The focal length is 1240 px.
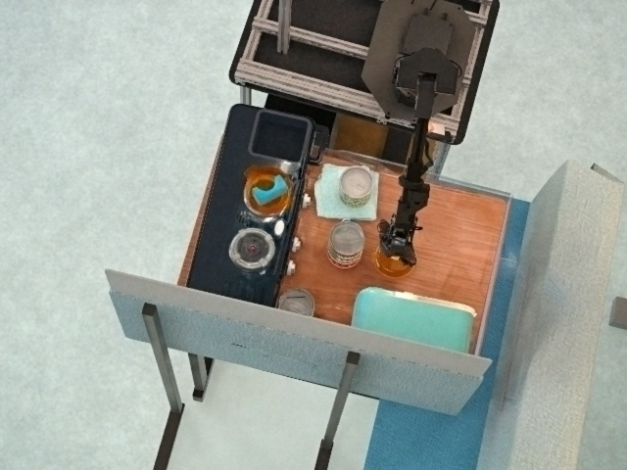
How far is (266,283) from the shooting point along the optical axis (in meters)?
2.362

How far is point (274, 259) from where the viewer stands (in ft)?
7.812

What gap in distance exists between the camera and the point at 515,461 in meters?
2.245

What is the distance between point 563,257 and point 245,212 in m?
0.616

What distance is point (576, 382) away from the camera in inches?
88.67

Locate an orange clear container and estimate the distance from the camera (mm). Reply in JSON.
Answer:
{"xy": [254, 175], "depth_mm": 2401}

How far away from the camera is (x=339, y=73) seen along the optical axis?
2557 millimetres

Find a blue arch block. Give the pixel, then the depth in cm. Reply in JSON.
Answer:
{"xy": [277, 189], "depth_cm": 238.3}

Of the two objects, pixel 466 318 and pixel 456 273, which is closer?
pixel 466 318

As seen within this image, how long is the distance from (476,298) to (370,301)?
27.4 cm

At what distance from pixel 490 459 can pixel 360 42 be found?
0.888m

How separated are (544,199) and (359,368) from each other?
1.884ft

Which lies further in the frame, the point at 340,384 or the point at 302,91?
the point at 302,91

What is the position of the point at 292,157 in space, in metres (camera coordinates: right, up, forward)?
(-0.042, 0.156, 2.486)

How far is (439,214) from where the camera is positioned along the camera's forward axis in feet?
8.106

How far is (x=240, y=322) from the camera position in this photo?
7.141ft

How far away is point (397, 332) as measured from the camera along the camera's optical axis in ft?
7.297

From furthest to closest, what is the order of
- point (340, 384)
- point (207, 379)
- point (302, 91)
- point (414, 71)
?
1. point (207, 379)
2. point (302, 91)
3. point (340, 384)
4. point (414, 71)

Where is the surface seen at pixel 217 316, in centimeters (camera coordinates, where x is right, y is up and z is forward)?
(-16.9, -14.3, 217.8)
